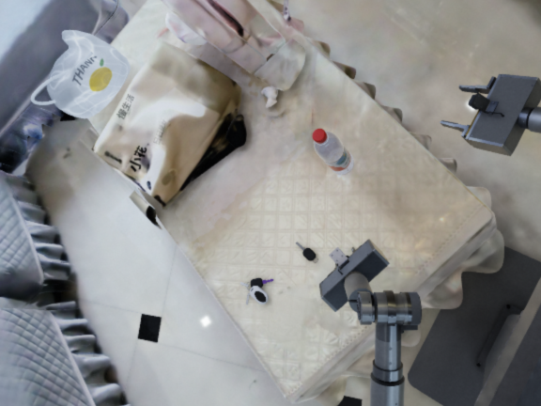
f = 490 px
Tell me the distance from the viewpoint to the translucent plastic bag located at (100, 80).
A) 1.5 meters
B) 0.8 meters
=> A
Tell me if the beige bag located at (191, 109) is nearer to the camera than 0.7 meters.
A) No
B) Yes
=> A
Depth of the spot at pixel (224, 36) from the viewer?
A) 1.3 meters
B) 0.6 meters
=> A
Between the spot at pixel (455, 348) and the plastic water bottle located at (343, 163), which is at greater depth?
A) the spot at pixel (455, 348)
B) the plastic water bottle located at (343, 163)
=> A
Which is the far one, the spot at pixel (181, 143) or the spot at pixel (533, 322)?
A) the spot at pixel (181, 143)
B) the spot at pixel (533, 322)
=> A
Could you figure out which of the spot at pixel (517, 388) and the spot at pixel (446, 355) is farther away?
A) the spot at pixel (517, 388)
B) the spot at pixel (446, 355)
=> B
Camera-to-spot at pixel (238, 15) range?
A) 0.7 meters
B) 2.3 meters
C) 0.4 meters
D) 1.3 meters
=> D
